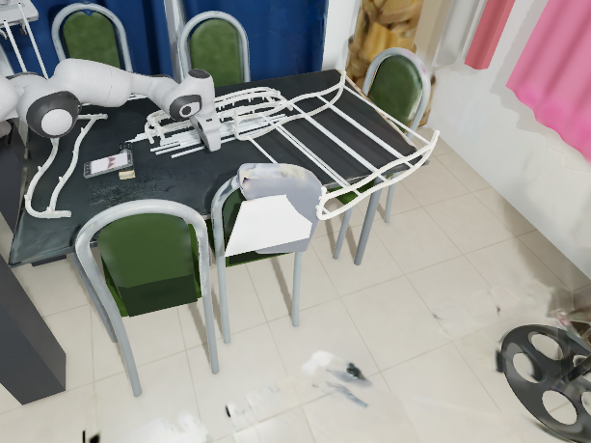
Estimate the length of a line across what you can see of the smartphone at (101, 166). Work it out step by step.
True span ≈ 15.8 cm
Endpoints: (83, 171), (131, 158)
Span in the image = √((131 − 83)² + (171 − 158)²) = 50 px
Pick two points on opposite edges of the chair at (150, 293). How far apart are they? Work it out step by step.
True span ≈ 31.5 cm
Endpoints: (104, 307), (209, 276)
Span in the image = √((209 − 104)² + (307 − 276)²) = 109 px
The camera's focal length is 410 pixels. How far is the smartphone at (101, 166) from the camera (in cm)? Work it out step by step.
Distance = focal length × true span / span in the image = 410 × 15.8 / 50 = 129.6 cm
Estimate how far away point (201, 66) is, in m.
2.00
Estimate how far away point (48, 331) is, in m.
1.44
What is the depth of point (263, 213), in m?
1.16
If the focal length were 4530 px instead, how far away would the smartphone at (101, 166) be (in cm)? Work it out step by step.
Distance = focal length × true span / span in the image = 4530 × 15.8 / 50 = 1431.5 cm
